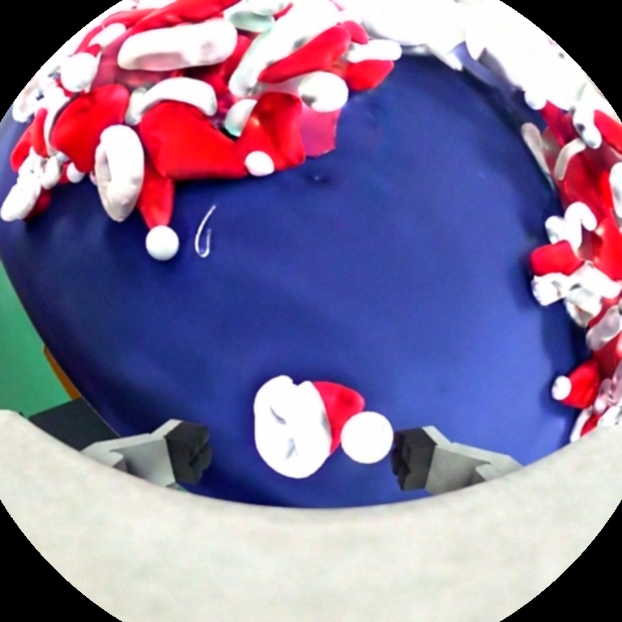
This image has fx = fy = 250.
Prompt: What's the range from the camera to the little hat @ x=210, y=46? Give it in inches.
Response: 2.0 in

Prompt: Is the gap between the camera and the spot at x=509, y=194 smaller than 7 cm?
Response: No

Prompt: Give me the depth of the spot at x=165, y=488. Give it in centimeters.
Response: 3.2 cm

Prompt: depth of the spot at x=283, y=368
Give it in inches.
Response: 4.2 in

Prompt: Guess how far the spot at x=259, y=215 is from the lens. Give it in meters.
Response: 0.106 m

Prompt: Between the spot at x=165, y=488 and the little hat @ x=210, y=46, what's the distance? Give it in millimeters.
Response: 133 mm

